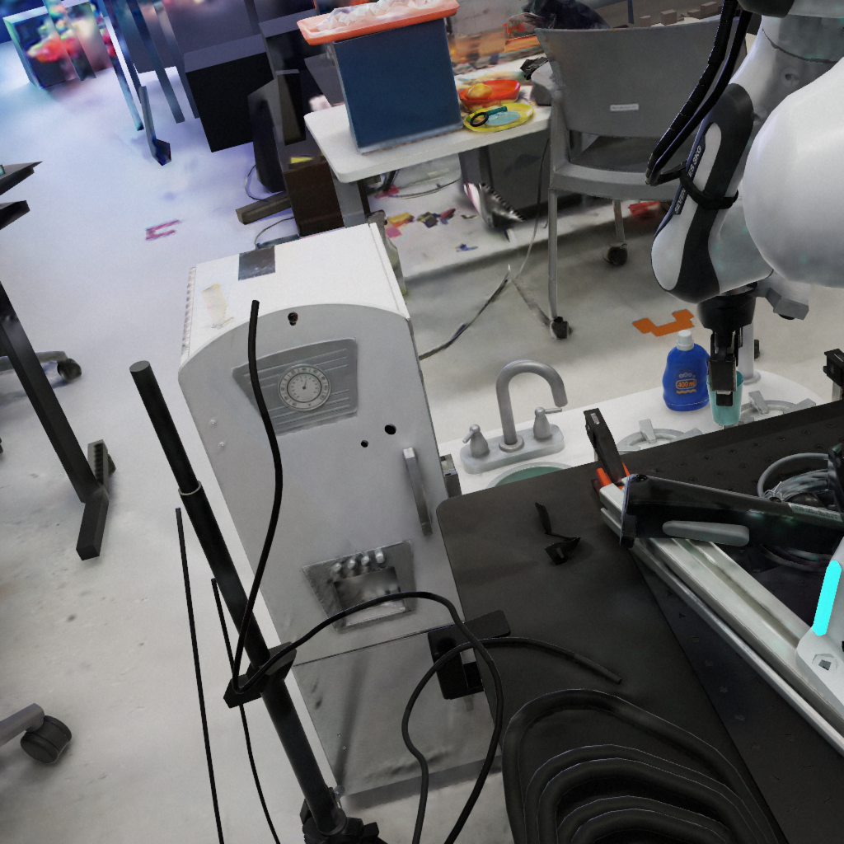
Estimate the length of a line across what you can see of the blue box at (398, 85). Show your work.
Physical span ~ 27.5 cm
Endpoints: (343, 98), (453, 73)
Span in the image = sqrt((453 - 343)**2 + (98 - 73)**2) = 113 px
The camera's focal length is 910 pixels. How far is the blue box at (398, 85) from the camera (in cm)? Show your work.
Depth = focal length * physical span / span in the image = 910 * 27.5 / 113 = 221.5 cm
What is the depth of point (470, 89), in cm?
244.7
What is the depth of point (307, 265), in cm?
116.1
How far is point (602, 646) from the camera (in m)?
0.746
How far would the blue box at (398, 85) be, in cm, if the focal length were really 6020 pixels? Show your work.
Depth = focal length * physical span / span in the image = 6020 * 27.5 / 113 = 1465.0 cm
